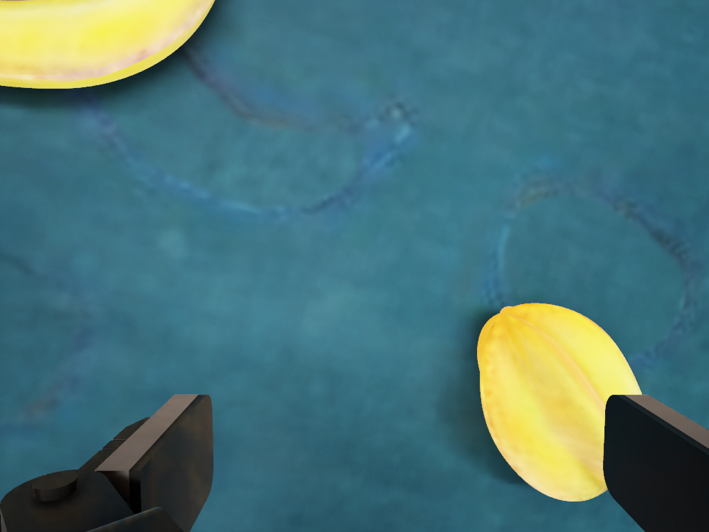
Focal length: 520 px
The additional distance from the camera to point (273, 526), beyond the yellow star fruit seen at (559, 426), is 3.9 cm.
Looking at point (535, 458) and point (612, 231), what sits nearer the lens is point (535, 458).
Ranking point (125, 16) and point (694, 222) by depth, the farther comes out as point (694, 222).
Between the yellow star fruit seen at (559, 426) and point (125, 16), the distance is 24.0 cm.
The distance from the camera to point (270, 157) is 24.4 cm.
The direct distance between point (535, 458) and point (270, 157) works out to 18.0 cm.
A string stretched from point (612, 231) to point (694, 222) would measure 4.7 cm.
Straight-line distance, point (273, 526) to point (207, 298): 11.7 cm.
